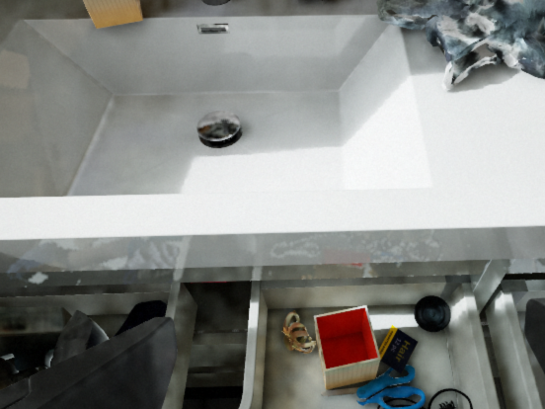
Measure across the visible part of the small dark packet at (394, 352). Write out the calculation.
Actual span: about 5.3 cm
Edge pixels: (387, 365), (405, 333)
Span in pixels = sqrt((405 - 387)^2 + (365 - 333)^2) = 37 px
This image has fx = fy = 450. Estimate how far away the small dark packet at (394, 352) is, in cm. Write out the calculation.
Depth = focal length * actual span / span in pixels = 450 * 5.3 / 37 = 64.5 cm
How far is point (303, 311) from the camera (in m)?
0.66
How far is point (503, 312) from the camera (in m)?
0.60
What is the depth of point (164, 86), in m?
0.74
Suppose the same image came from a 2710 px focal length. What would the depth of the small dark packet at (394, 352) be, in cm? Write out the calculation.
Depth = focal length * actual span / span in pixels = 2710 * 5.3 / 37 = 388.2 cm
